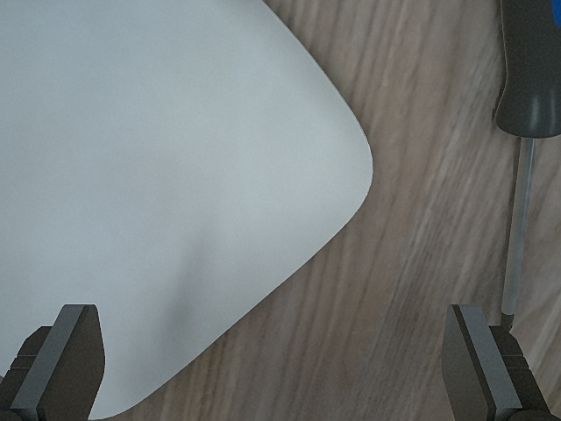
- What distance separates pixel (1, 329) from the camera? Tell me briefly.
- I'd say 31.6 cm.
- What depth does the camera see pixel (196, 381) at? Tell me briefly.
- 34.7 cm or so.
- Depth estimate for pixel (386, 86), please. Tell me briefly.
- 27.4 cm from the camera.
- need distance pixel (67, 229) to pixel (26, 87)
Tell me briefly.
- Looks like 6.5 cm.
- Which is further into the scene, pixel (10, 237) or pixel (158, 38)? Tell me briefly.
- Pixel (10, 237) is more distant.
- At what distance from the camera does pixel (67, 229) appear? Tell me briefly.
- Looks like 30.1 cm.
